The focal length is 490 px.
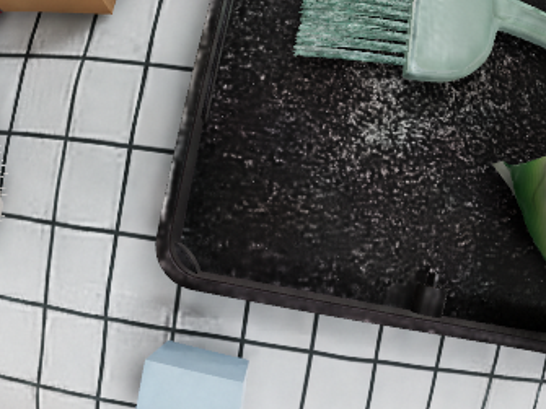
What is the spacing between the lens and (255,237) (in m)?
0.257

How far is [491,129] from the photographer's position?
0.883 ft

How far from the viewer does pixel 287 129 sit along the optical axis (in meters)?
0.262

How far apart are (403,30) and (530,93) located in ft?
0.291

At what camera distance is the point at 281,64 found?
26.4cm

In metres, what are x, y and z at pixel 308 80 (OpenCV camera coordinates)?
(0.020, -0.068, 0.265)

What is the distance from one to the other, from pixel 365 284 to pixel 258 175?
3.21 inches

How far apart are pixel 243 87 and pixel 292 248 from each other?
90 mm

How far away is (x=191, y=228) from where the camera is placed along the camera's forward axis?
25.5cm

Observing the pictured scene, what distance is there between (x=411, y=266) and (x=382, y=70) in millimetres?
110

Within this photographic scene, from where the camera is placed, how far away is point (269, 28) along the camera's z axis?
0.868 feet

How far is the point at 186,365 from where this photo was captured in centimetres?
21.5

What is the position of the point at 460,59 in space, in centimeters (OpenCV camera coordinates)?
(10.4, -8.3, 25.7)

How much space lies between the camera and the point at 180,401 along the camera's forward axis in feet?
0.678

